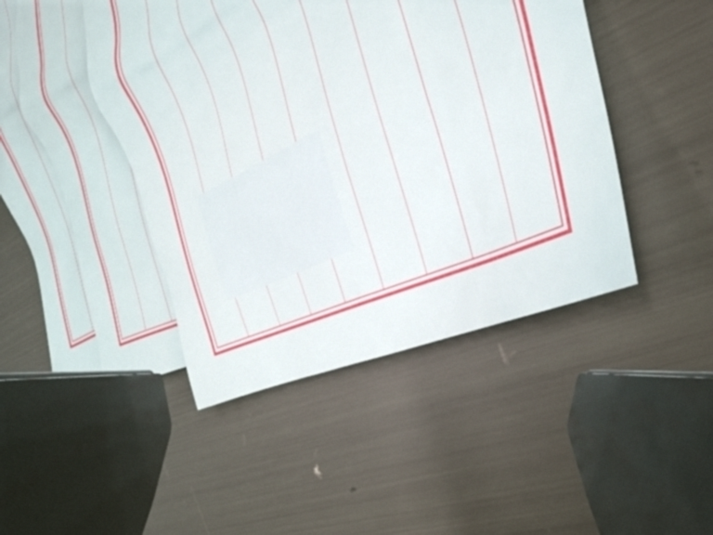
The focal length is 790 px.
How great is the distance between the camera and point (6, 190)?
1.198ft

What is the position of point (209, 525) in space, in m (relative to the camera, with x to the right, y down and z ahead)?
(-0.058, 0.101, 0.312)

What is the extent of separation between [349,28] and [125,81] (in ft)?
0.316

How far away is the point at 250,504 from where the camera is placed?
29.7 centimetres

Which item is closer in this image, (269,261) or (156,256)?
(269,261)

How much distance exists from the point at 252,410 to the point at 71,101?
0.147 meters

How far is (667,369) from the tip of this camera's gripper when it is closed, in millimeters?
112

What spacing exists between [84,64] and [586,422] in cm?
26.9

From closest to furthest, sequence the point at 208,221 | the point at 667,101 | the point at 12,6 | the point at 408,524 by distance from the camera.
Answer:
the point at 667,101 → the point at 408,524 → the point at 208,221 → the point at 12,6

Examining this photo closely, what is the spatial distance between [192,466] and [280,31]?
0.171 metres

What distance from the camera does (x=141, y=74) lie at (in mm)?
287

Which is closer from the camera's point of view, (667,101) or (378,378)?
(667,101)

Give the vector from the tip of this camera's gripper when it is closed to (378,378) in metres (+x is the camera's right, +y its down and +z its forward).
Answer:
(0.005, 0.016, 0.137)

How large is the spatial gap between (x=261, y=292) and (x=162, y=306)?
5.7 centimetres

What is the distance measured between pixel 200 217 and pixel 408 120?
3.65 inches

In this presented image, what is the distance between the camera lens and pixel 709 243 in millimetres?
191

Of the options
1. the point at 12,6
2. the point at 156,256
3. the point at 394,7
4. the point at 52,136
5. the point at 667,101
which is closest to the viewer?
the point at 667,101

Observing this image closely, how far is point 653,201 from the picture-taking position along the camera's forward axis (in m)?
0.199

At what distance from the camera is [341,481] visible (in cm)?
26.9

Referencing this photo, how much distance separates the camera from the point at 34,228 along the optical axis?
36.3 centimetres

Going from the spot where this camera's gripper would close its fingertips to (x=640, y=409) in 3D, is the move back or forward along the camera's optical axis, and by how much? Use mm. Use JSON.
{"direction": "back", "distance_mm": 27}

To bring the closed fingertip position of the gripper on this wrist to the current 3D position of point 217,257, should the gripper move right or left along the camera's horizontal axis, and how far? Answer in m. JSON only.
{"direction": "left", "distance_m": 0.051}

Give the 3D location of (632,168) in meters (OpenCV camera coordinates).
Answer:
(0.070, -0.025, 0.201)

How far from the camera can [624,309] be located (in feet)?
0.674

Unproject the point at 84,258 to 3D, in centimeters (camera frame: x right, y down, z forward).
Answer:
(-11.6, -0.4, 33.7)

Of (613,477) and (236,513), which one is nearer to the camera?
(613,477)

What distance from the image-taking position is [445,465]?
243 millimetres
